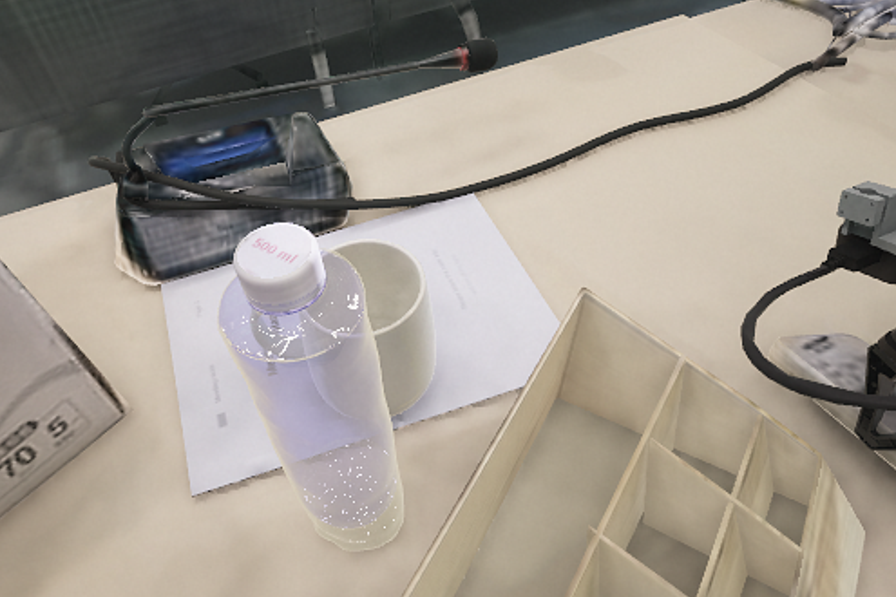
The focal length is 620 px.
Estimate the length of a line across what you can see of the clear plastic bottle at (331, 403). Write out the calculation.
Real span ≈ 5.4 cm
Edge pixels: (264, 425), (383, 386)
Span in pixels = √((383 − 264)² + (425 − 386)²) = 125 px
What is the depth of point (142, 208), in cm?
56.5
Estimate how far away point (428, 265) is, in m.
0.526
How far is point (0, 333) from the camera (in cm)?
35.2
